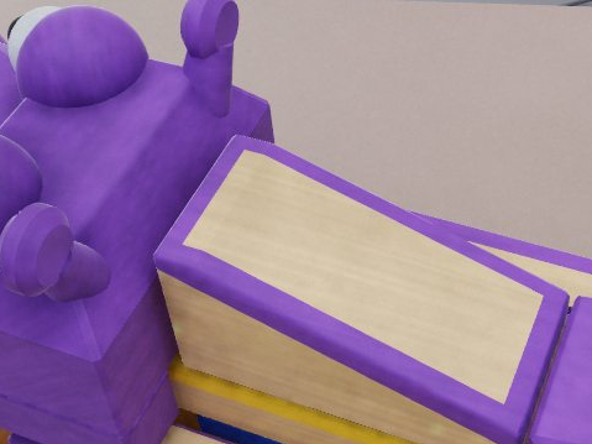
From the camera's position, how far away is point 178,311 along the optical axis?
0.192 metres

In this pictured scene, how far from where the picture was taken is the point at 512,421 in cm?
17.8

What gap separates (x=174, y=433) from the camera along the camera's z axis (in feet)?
0.711

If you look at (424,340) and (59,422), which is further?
(59,422)

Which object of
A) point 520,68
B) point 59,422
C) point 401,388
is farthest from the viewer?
point 520,68

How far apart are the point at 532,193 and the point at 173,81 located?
203 mm

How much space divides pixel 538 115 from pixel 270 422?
0.756ft

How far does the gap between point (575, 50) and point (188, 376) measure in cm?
27.1

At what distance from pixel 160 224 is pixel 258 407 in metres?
0.039

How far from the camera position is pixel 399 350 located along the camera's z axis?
0.593ft

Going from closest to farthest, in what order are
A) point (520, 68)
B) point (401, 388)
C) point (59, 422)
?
point (401, 388), point (59, 422), point (520, 68)

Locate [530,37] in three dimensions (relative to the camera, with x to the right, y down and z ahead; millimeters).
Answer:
(92, -72, 434)

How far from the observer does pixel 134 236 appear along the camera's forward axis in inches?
7.47

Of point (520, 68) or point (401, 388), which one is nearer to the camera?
point (401, 388)

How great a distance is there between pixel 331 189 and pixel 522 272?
0.036 metres

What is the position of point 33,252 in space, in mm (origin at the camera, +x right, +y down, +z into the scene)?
(-38, 4, 165)

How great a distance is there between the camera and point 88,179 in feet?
0.623

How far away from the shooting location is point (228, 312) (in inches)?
7.32

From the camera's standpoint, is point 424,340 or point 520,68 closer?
point 424,340

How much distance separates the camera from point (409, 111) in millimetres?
412

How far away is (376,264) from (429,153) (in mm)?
212

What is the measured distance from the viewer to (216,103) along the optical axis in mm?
207

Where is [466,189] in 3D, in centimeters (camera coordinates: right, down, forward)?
(5.9, -1.1, 38.3)
